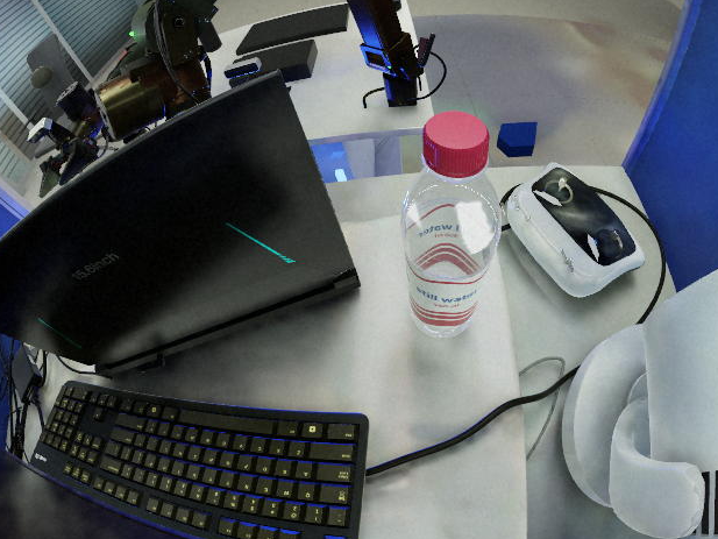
Query: Which one's further back, the power supply located at [20, 371] or the surface at [460, 105]?
Result: surface at [460, 105]
Query: Do you think the black laptop located at [164, 266] or the white rounded box located at [559, 201] is closer to the camera?
Result: black laptop
Query: how far is it the black laptop located at [164, 266] to the white rounded box located at [559, 201]
(Unit: inches)
Result: 16.7
Query: How far off is the clear water bottle located at [469, 219] from the power supply located at [20, 371]? (Unit: inches)
Result: 27.0
Query: Give the depth of the clear water bottle located at [469, 219] relative to the camera. (Unit: inches)
Result: 7.0
Query: Please tell me the depth of the surface at [115, 108] as seen from the camera. (Unit: inches)
Result: 9.7
Query: Checking: how far is the surface at [277, 337] from my camera right now? (Unit: inches)
Result: 14.4
